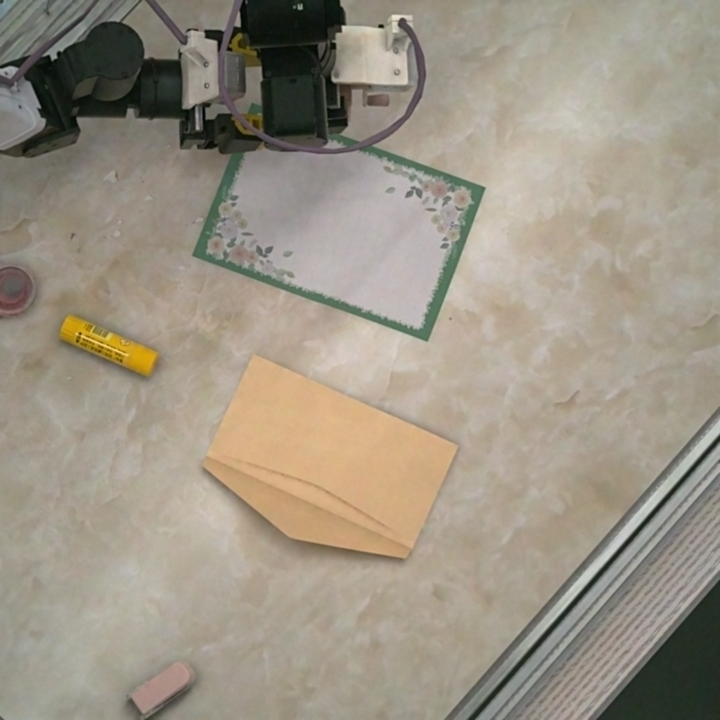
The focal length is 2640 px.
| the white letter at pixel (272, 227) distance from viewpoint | 9 ft |
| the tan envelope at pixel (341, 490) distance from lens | 8 ft |
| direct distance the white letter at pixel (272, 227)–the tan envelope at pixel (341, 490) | 1 ft |
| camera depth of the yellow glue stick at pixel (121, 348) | 8 ft |
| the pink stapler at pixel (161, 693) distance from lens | 8 ft |
